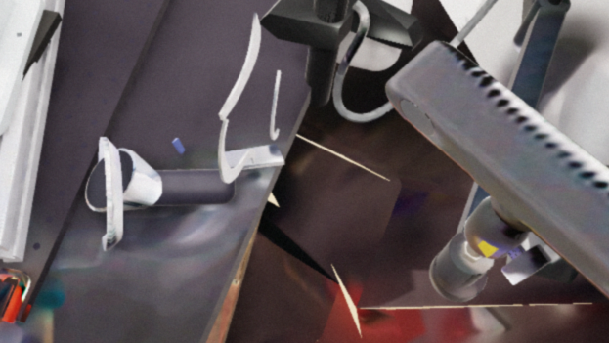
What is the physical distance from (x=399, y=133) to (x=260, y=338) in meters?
0.60

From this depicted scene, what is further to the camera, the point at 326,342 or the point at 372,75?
the point at 372,75

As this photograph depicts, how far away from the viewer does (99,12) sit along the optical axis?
575 millimetres

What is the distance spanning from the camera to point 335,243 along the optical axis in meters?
1.23

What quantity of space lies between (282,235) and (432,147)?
1.451 ft

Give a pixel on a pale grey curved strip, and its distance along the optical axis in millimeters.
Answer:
(246, 157), 455 millimeters

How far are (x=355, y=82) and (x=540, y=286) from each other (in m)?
0.67

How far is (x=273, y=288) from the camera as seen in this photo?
1176 mm

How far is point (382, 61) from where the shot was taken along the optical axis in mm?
539

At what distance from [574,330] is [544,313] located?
0.220ft

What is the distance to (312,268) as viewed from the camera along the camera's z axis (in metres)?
1.20

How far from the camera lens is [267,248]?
1.22 metres

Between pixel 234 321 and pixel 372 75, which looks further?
pixel 372 75

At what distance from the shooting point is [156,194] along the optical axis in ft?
1.53

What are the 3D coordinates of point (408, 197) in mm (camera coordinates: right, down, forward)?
(246, 63, 1290)

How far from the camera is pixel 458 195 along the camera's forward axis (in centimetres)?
129.8

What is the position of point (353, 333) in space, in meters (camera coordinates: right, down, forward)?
(0.103, 0.341, 1.140)
